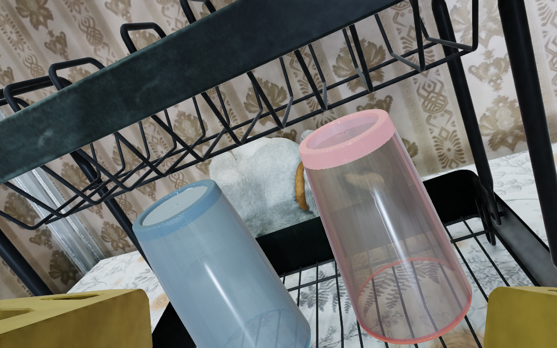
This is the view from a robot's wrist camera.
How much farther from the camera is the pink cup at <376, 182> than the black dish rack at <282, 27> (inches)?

4.6 in

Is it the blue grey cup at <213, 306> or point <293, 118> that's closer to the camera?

the blue grey cup at <213, 306>

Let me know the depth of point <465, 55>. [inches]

18.1 in

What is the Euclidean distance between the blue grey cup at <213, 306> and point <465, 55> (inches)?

16.1 in

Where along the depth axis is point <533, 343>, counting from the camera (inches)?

2.2 in

